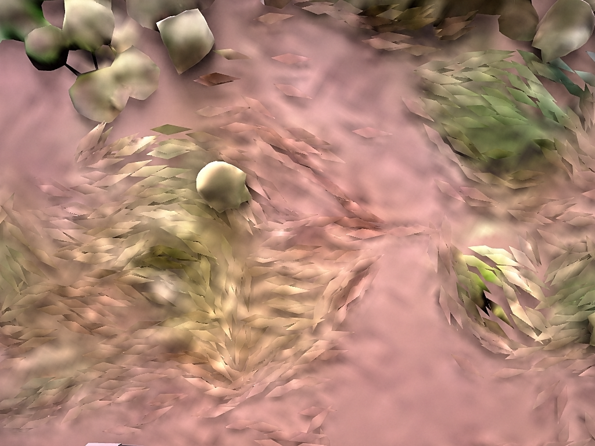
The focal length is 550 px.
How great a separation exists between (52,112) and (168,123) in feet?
0.09

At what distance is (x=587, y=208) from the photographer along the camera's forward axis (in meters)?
0.13

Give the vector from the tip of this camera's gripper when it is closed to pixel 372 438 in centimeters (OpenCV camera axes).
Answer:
(2.2, 1.0, 4.6)

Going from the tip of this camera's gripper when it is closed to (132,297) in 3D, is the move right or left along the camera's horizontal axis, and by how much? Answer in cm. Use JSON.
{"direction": "left", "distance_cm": 3.6}

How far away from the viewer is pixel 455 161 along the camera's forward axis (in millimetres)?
128

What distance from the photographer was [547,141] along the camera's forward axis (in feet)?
0.42

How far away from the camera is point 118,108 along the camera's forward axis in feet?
0.43

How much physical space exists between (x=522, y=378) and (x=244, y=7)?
0.371 ft

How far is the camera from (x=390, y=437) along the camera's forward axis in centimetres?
13.6

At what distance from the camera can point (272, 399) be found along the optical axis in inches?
5.37

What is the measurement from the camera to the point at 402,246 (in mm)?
133

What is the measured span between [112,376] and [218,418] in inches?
1.11

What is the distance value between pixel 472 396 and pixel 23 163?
125mm

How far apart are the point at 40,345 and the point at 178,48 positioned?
8.1 centimetres

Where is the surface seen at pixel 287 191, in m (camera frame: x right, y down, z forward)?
(-0.002, -0.008, 0.133)

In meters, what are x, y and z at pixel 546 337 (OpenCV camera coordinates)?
(0.059, 0.027, 0.130)

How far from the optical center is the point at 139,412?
0.451ft

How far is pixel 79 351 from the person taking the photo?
5.39 inches

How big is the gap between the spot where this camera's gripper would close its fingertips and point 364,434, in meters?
0.05

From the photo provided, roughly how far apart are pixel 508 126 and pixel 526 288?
0.129ft

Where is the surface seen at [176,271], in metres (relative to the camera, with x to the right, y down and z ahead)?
(-0.030, 0.012, 0.135)
